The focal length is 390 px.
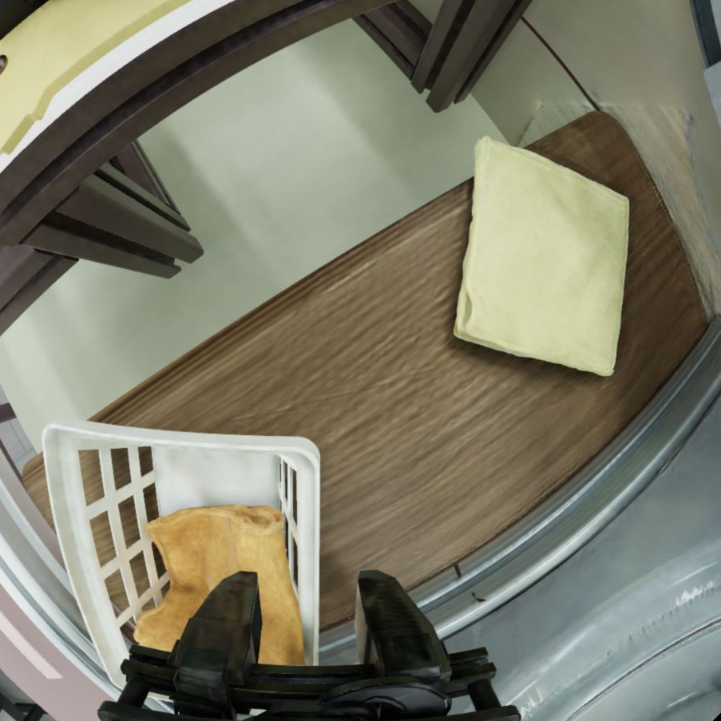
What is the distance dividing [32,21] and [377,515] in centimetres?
24.4

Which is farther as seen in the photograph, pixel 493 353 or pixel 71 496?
pixel 493 353

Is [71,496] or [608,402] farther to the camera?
[608,402]

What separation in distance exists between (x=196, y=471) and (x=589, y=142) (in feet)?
0.924

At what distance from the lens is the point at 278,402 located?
175 mm

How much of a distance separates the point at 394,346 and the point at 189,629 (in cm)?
13.9

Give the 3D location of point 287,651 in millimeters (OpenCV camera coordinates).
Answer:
(-24, 114, 121)

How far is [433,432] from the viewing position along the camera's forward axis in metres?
0.185

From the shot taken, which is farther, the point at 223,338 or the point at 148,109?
the point at 223,338

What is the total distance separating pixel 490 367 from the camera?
0.184 metres

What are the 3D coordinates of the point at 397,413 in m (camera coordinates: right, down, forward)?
(0.017, 0.025, 0.182)

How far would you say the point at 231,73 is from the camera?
10.7cm

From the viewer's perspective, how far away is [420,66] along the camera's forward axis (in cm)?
25.4

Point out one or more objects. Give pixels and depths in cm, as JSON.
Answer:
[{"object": "yellow cloth", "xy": [511, 289], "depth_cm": 17.3}, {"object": "white basket", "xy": [185, 461], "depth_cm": 17.2}]

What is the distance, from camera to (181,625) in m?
0.147

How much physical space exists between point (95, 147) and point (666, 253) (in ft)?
0.998

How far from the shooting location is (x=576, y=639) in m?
0.119

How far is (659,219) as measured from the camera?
0.189m
